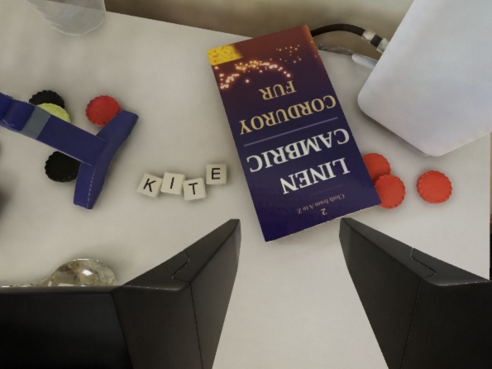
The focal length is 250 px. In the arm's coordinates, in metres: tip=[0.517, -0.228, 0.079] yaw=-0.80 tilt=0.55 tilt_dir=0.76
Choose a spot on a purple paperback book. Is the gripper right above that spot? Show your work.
Purple paperback book: pixel (298, 187)
Going straight down, the gripper lands at: (281, 232)
Error right in the image ≈ 0.016 m
Error up in the image ≈ 0.038 m
Image right, in the arm's axes = (cos(yaw), sin(yaw)) = (cos(-0.80), sin(-0.80)) = (0.697, -0.717)
Image up, in the arm's axes = (-sin(yaw), cos(yaw)) = (0.717, 0.697)
Move = error right × image right + error up × image up = 0.016 × (0.697, -0.717) + 0.038 × (0.717, 0.697) = (0.038, 0.015) m
Goal = tip + move = (0.517, -0.228) + (0.038, 0.015) = (0.555, -0.213) m
Distance to move = √(0.038² + 0.015²) = 0.041 m
Lined up (within 0.02 m)? 0.041 ≥ 0.02, so no
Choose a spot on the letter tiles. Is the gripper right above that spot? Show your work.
Letter tiles: pixel (155, 187)
Going straight down, the gripper lands at: (281, 232)
Error right in the image ≈ -0.117 m
Error up in the image ≈ 0.044 m
Image right, in the arm's axes = (cos(yaw), sin(yaw)) = (cos(-0.80), sin(-0.80)) = (0.697, -0.717)
Image up, in the arm's axes = (-sin(yaw), cos(yaw)) = (0.717, 0.697)
Move = error right × image right + error up × image up = -0.117 × (0.697, -0.717) + 0.044 × (0.717, 0.697) = (-0.050, 0.115) m
Goal = tip + move = (0.517, -0.228) + (-0.050, 0.115) = (0.467, -0.113) m
Distance to move = √((-0.050)² + 0.115²) = 0.125 m
Lined up (within 0.02 m)? 0.125 ≥ 0.02, so no
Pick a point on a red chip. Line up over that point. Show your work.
Red chip: pixel (437, 193)
Going straight down, the gripper lands at: (281, 232)
Error right in the image ≈ 0.151 m
Error up in the image ≈ 0.036 m
Image right, in the arm's axes = (cos(yaw), sin(yaw)) = (cos(-0.80), sin(-0.80)) = (0.697, -0.717)
Image up, in the arm's axes = (-sin(yaw), cos(yaw)) = (0.717, 0.697)
Move = error right × image right + error up × image up = 0.151 × (0.697, -0.717) + 0.036 × (0.717, 0.697) = (0.131, -0.083) m
Goal = tip + move = (0.517, -0.228) + (0.131, -0.083) = (0.648, -0.311) m
Distance to move = √(0.131² + (-0.083)²) = 0.155 m
Lined up before the move (within 0.02 m)? 0.155 ≥ 0.02, so no
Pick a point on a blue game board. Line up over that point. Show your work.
Blue game board: pixel (114, 131)
Going straight down, the gripper lands at: (281, 232)
Error right in the image ≈ -0.153 m
Error up in the image ≈ 0.094 m
Image right, in the arm's axes = (cos(yaw), sin(yaw)) = (cos(-0.80), sin(-0.80)) = (0.697, -0.717)
Image up, in the arm's axes = (-sin(yaw), cos(yaw)) = (0.717, 0.697)
Move = error right × image right + error up × image up = -0.153 × (0.697, -0.717) + 0.094 × (0.717, 0.697) = (-0.039, 0.175) m
Goal = tip + move = (0.517, -0.228) + (-0.039, 0.175) = (0.478, -0.053) m
Distance to move = √((-0.039)² + 0.175²) = 0.179 m
Lined up before the move (within 0.02 m)? 0.179 ≥ 0.02, so no
